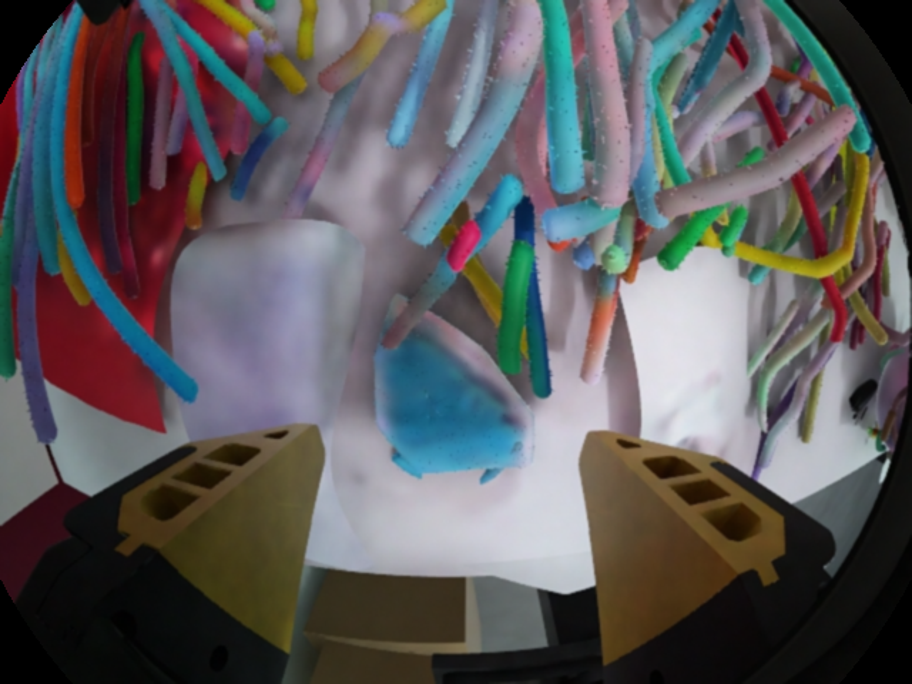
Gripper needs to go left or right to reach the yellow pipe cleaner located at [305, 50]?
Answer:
Left
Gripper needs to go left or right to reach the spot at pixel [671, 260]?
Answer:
Right
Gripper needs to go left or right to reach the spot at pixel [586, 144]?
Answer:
Right
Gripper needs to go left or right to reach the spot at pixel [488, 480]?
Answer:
Right
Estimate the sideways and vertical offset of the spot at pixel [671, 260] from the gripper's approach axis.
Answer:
5.4 cm right, 5.2 cm up
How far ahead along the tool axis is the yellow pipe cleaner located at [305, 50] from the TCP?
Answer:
6.1 cm
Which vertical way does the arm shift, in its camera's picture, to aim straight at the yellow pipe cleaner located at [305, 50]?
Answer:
Up
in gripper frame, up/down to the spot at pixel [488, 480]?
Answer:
4.0 cm down
